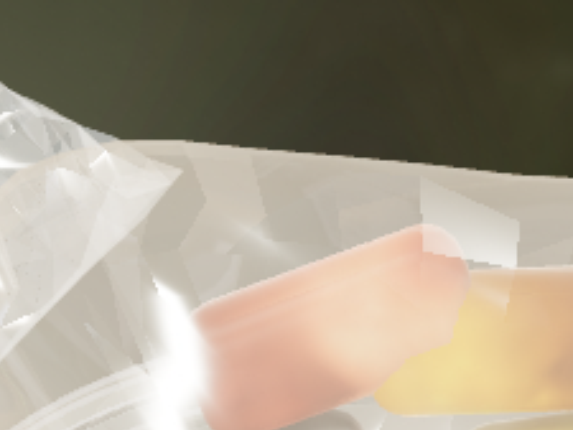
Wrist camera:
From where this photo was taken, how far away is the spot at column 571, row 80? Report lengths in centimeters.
36.5 centimeters

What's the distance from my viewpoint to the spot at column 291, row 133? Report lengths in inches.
14.3 inches

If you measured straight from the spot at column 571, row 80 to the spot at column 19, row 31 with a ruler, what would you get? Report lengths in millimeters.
113 millimeters

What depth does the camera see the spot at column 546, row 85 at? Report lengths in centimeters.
36.5 centimeters

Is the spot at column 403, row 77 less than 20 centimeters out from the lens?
no

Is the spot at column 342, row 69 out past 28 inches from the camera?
no

